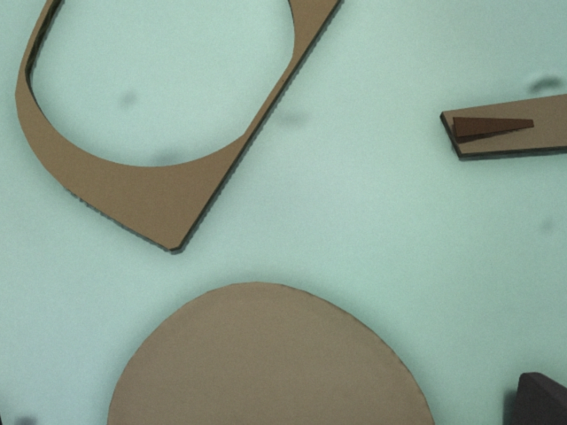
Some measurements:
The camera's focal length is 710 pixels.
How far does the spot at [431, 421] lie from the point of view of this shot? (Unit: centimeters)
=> 11.8 cm.
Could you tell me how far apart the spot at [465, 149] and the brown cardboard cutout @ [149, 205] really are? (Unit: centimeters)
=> 5.8 cm.
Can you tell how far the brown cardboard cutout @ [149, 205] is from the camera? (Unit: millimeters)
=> 129 mm.
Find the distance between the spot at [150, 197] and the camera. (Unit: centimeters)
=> 12.9 cm.
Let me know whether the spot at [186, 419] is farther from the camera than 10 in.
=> No.
